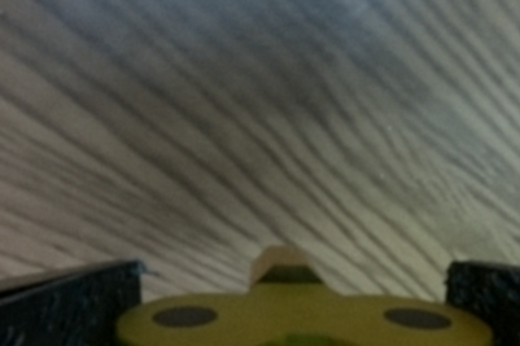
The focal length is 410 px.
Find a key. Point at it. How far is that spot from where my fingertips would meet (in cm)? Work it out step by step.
Where the fingertips would meet: at (292, 295), depth ≈ 7.1 cm
Key: at (305, 329), depth ≈ 5.1 cm
Ahead = object depth - fingertip depth = 5.1 - 7.1 = -2.0 cm
Right of the fingertips ≈ 0.0 cm
Down from the fingertips ≈ -0.2 cm
Distance = sqrt(ahead^2 + right^2 + down^2) = sqrt((-2.0)^2 + 0.0^2 + (-0.2)^2) = 2.0 cm
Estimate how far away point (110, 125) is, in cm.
11.3
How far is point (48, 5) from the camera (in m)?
0.094
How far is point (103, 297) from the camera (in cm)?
5.4
